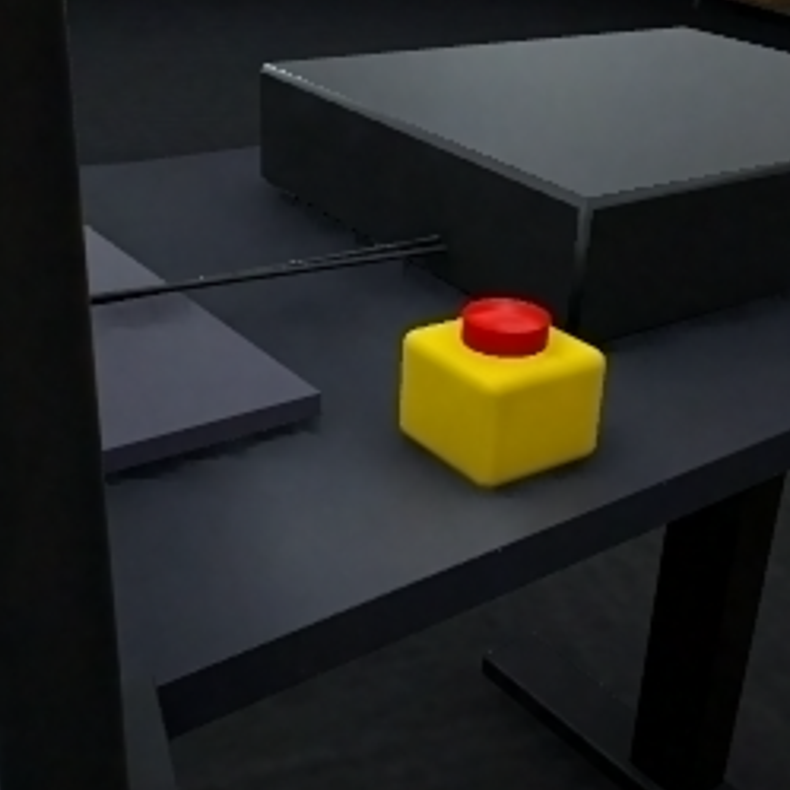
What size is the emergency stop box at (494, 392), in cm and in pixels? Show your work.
Actual size ≈ 9.0 cm
Edges: (403, 387), (599, 399)
Size in pixels = √((599 − 403)² + (399 − 387)²) = 196 px
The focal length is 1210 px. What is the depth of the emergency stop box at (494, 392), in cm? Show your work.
Depth = focal length × actual size ÷ size in pixels = 1210 × 9.0 ÷ 196 = 55.6 cm
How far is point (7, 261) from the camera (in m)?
0.23
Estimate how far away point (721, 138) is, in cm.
76.6
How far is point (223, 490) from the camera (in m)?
0.53
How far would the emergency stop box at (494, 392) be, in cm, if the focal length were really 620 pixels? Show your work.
Depth = focal length × actual size ÷ size in pixels = 620 × 9.0 ÷ 196 = 28.5 cm
